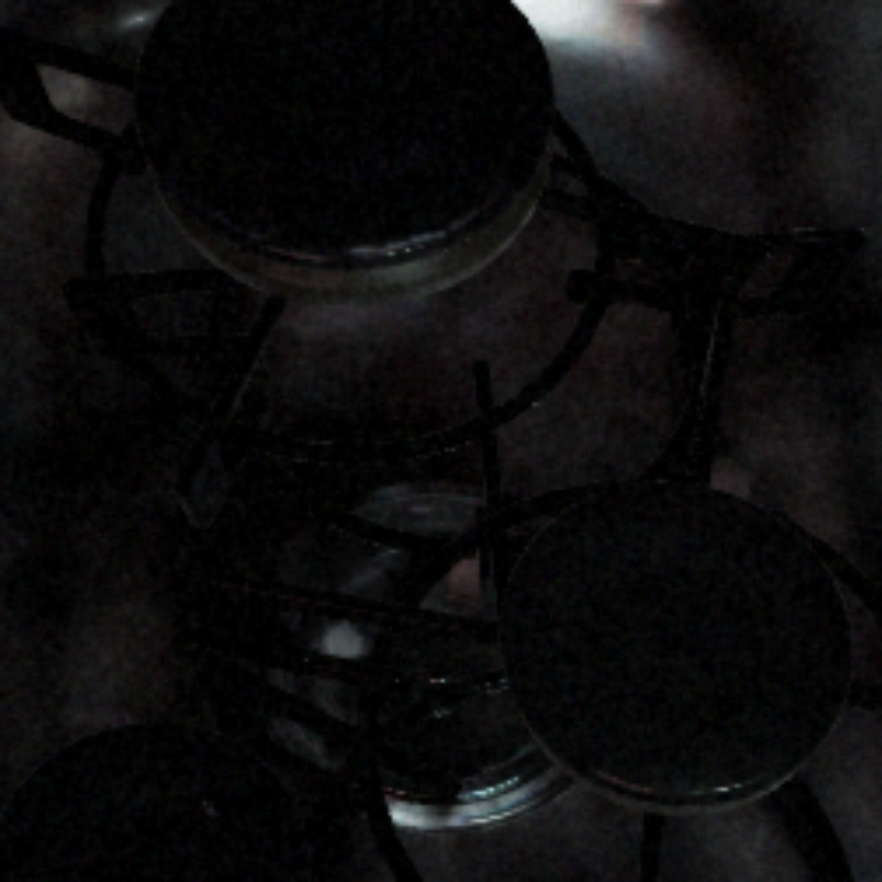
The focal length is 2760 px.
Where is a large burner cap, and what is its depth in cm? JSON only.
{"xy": [278, 110], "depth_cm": 65.6}
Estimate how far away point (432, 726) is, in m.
0.714
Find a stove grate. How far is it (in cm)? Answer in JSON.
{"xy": [26, 89], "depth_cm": 70.8}
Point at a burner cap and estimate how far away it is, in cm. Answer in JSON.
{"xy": [614, 635], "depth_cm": 58.7}
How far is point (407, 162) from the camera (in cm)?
64.8
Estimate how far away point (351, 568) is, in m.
0.720
